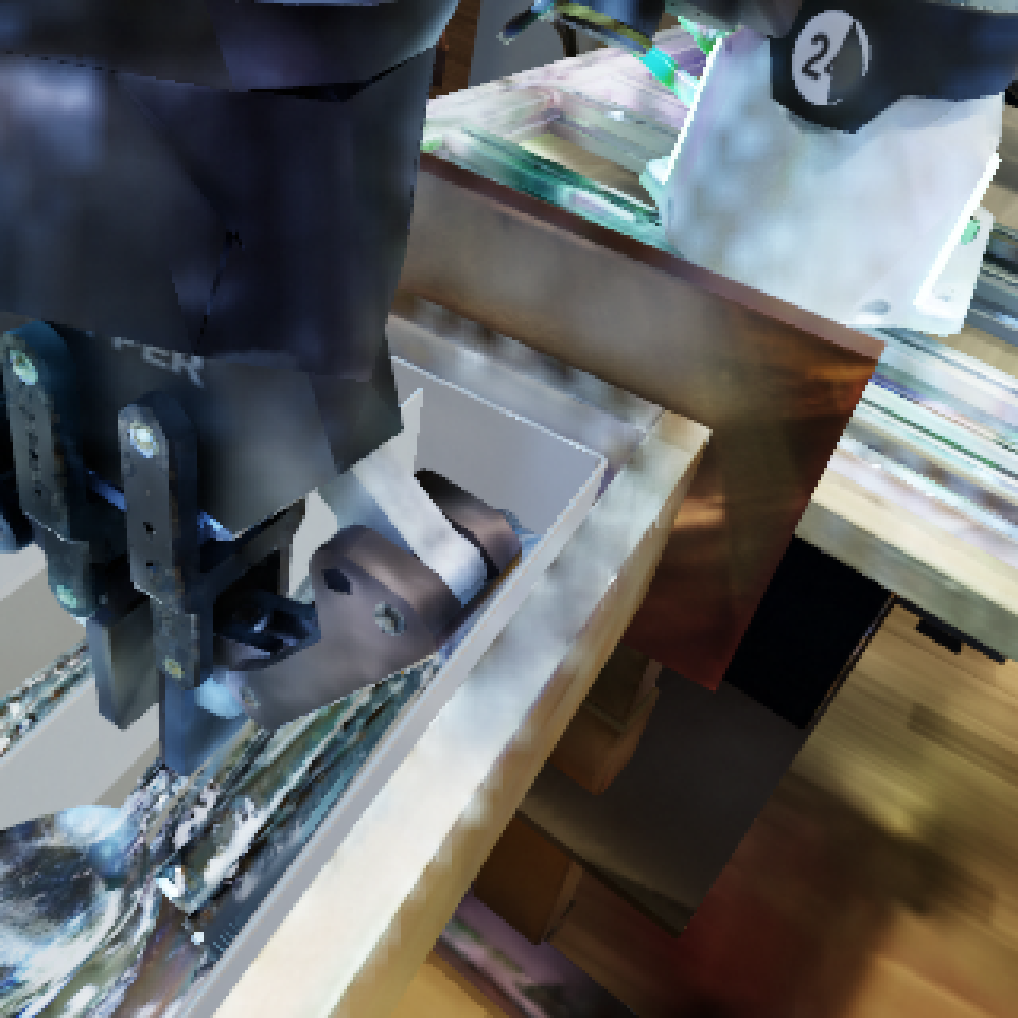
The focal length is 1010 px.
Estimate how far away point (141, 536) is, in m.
0.17
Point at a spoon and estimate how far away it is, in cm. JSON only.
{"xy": [46, 892], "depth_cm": 22.4}
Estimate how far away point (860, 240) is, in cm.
45.9
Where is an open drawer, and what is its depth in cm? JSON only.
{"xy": [755, 421], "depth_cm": 33.1}
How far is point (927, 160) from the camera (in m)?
0.44
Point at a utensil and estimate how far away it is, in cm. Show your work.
Location: (202, 857)
Opposite edges: (168, 897), (327, 738)
Size in the image = √((327 - 168)² + (897 - 738)²) = 225 px
Real size ≈ 5.8 cm
Depth = focal length · real size / size in the image = 1010 · 5.8 / 225 = 26.0 cm
